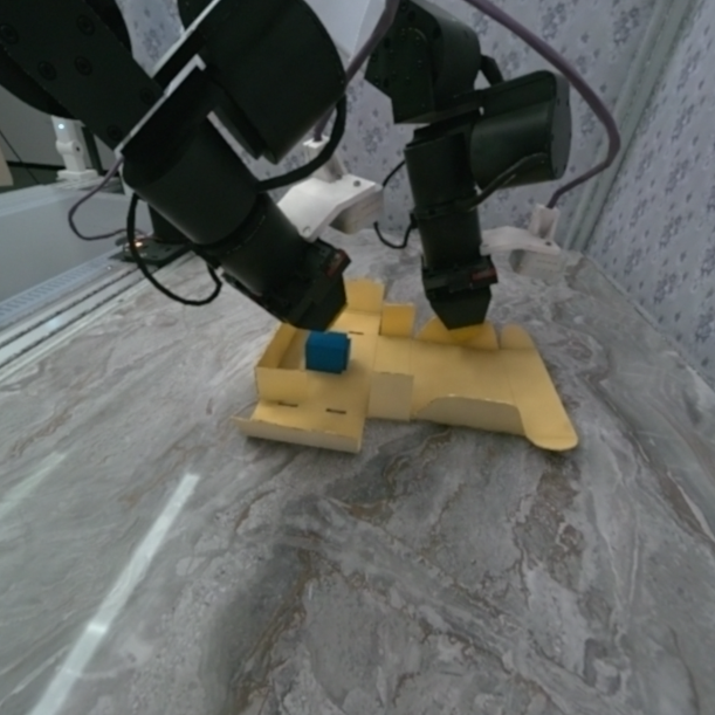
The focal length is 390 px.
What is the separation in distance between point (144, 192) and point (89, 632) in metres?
0.23

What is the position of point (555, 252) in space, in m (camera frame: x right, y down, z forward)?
(0.175, -0.092, 0.363)

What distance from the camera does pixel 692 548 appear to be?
267 mm

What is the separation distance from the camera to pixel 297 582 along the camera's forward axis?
0.22 m

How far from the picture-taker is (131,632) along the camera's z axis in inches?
7.53

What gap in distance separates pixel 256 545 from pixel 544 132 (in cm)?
33.8

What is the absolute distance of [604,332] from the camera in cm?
53.4

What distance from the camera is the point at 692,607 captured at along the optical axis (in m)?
0.23

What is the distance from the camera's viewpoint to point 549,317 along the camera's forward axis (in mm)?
561

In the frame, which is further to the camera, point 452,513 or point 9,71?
point 452,513

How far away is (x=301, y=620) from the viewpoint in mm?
204

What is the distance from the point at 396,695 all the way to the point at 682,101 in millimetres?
873

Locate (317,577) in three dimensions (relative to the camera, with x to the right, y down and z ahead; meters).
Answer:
(-0.025, 0.134, 0.225)

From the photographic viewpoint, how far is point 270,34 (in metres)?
0.20

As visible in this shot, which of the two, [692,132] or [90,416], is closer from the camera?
[90,416]

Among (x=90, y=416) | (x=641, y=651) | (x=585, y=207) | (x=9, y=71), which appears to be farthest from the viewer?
(x=585, y=207)

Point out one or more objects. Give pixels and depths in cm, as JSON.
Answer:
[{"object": "yellow unfolded box", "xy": [476, 396], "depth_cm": 38.4}, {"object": "small blue block", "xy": [328, 345], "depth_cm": 38.3}]
